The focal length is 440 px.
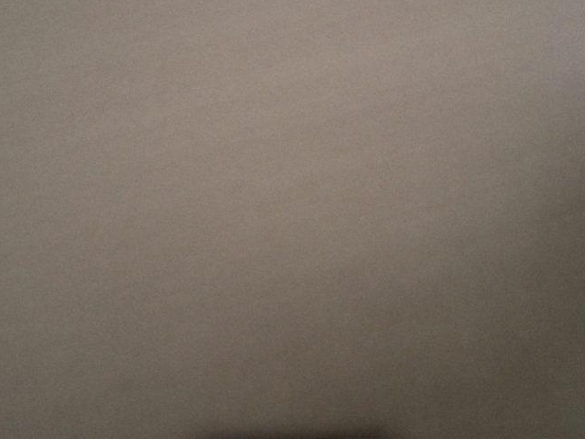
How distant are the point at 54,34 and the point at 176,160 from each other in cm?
4.6

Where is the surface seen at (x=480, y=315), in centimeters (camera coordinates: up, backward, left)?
(-2.1, -9.8, -4.1)

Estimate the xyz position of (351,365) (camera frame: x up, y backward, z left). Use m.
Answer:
(-0.031, -0.095, -0.013)

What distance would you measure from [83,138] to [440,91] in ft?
0.282

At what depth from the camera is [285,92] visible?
10.6cm

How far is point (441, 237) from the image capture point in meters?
0.101

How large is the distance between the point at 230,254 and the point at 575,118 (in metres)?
0.087

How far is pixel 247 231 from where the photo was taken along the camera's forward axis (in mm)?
100

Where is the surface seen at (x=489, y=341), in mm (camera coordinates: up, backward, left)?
(-26, -97, -42)

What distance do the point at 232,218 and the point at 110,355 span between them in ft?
0.131

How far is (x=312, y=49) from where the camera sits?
0.353 feet

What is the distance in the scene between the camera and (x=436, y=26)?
0.109 m

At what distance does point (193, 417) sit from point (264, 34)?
0.090m

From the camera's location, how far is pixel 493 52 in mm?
109

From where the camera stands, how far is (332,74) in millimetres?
107

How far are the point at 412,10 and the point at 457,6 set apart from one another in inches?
0.44

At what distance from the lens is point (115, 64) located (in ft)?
0.348

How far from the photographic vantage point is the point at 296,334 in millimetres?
96
